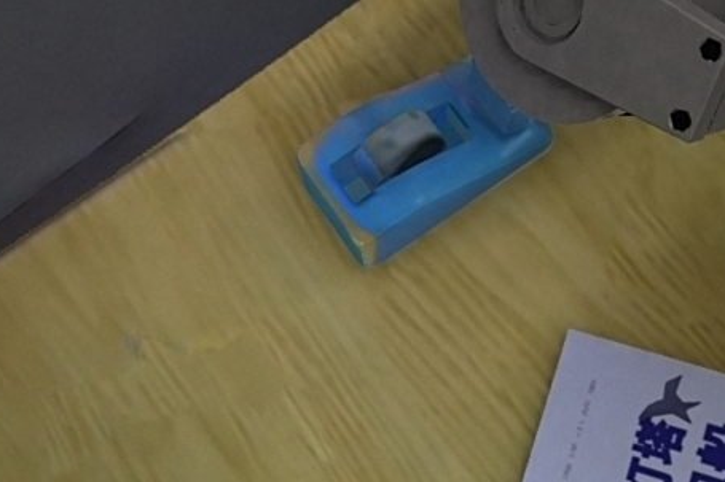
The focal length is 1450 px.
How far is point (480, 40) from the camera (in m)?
0.37
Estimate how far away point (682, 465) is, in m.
0.59
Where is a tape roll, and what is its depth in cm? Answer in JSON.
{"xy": [383, 153], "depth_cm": 61.1}
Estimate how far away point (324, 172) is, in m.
0.62
